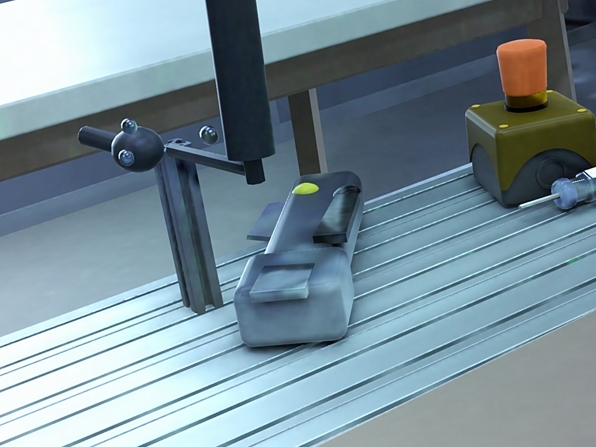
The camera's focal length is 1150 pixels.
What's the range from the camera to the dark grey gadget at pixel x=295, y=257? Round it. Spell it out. sixty-seven centimetres
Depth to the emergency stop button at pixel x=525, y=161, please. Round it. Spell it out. seventy-nine centimetres
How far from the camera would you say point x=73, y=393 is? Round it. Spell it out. sixty-four centimetres
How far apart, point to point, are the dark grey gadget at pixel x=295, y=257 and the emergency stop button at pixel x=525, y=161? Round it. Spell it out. twenty-one centimetres
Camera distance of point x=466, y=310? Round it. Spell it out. sixty-six centimetres
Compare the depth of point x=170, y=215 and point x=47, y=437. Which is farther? point x=170, y=215
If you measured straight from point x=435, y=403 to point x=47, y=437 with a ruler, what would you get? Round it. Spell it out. forty centimetres
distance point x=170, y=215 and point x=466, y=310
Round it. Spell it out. nineteen centimetres
